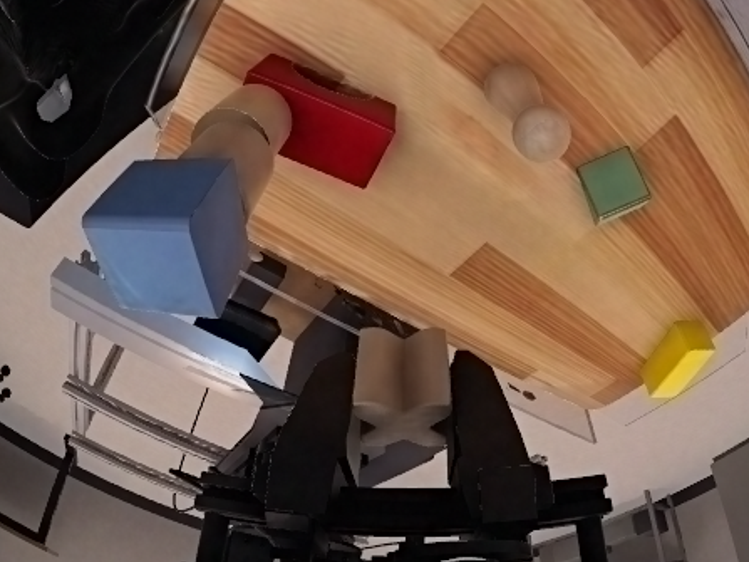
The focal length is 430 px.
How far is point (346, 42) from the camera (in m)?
0.158
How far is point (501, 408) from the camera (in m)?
0.100
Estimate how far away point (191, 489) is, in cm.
54.2
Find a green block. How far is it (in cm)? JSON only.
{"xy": [602, 190], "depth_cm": 19.0}
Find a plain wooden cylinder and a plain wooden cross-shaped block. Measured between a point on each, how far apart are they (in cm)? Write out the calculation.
Plain wooden cylinder: at (262, 99), depth ≈ 13.0 cm
Plain wooden cross-shaped block: at (401, 401), depth ≈ 10.5 cm
Difference in the image plane ≈ 10.3 cm
Depth difference = 13.0 − 10.5 = 2.5 cm
Distance = √(difference in the image plane² + depth difference²) = √(10.3² + 2.5²) = 10.6 cm
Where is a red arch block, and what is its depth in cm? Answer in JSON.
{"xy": [329, 126], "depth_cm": 15.2}
